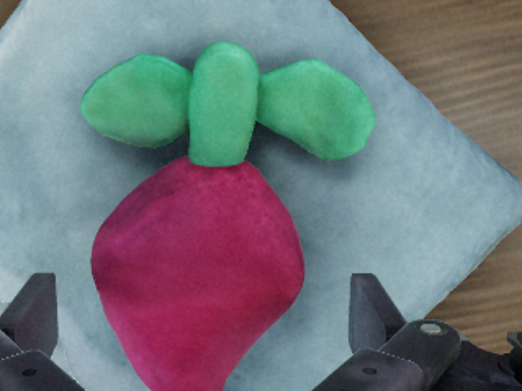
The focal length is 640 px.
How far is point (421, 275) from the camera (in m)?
0.209
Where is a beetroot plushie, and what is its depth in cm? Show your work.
Pixel: (164, 247)
Endpoints: (122, 348), (253, 55)
Size in the image = √((253 - 122)² + (348 - 55)²) = 321 px
Actual size ≈ 9.3 cm
Distance = focal length · actual size / size in the image = 640 · 9.3 / 321 = 18.5 cm
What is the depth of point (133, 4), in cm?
19.3
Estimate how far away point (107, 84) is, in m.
0.193
